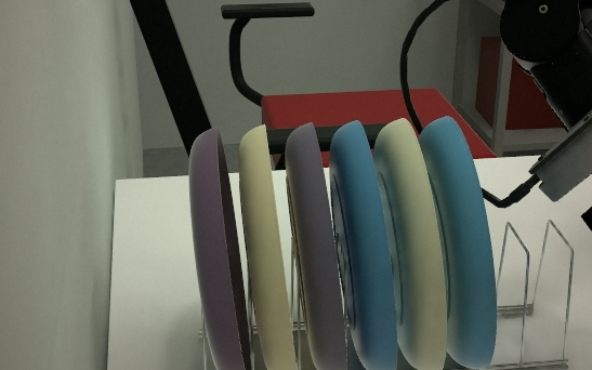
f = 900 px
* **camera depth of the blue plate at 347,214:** 61.8cm.
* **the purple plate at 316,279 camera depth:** 59.6cm.
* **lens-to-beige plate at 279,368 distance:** 62.5cm.
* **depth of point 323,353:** 62.3cm.
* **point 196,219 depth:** 59.6cm.
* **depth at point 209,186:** 60.0cm.
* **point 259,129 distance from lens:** 65.8cm.
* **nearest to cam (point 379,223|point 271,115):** Point 379,223.
